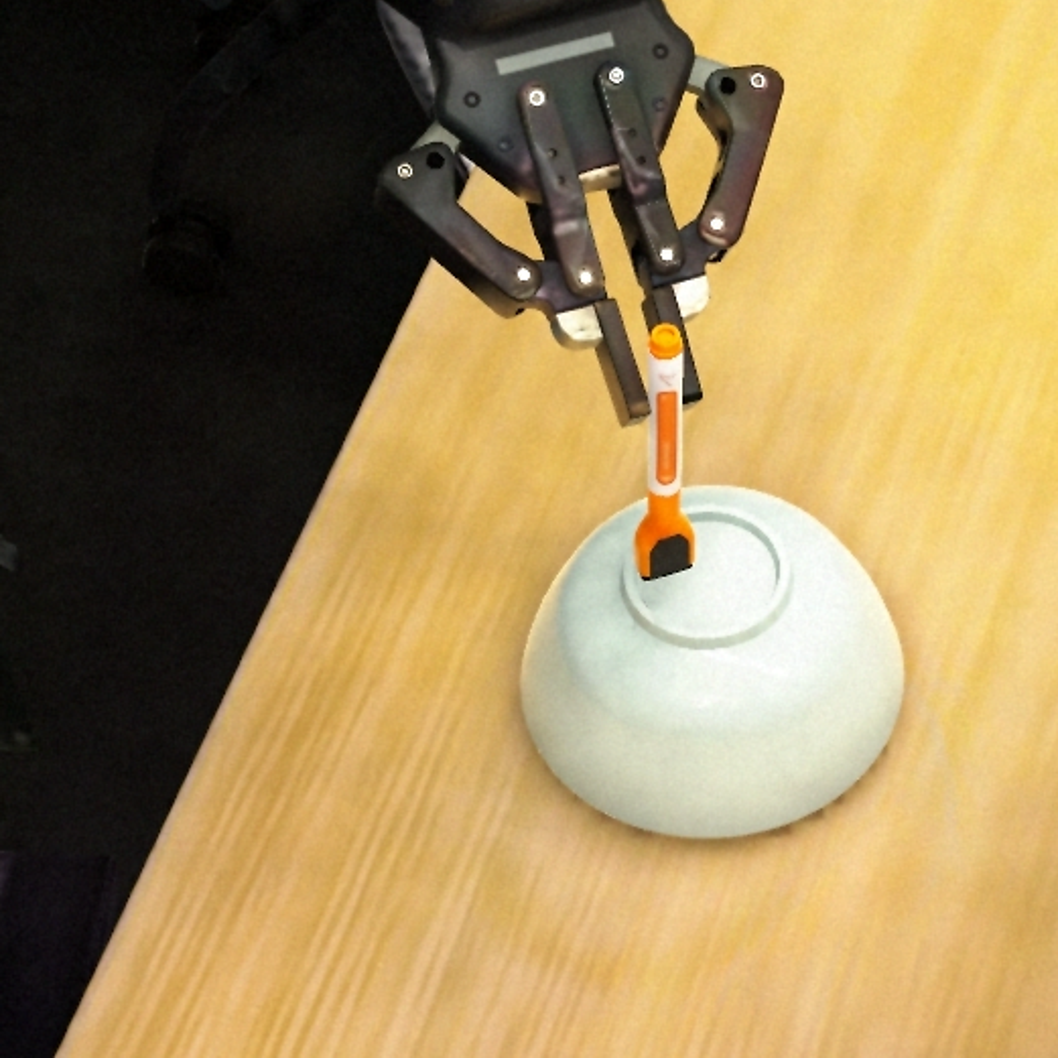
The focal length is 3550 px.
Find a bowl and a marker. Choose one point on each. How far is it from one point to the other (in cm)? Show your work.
Bowl: pixel (673, 693), depth ≈ 114.6 cm
Marker: pixel (658, 346), depth ≈ 104.4 cm
Difference in the image plane ≈ 11.1 cm
Depth difference = 114.6 - 104.4 = 10.2 cm
Total distance = √(difference in the image plane² + depth difference²) = √(11.1² + 10.2²) = 15.1 cm
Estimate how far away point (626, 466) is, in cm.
127.2
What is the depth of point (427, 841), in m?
1.177
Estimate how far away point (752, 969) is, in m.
1.141
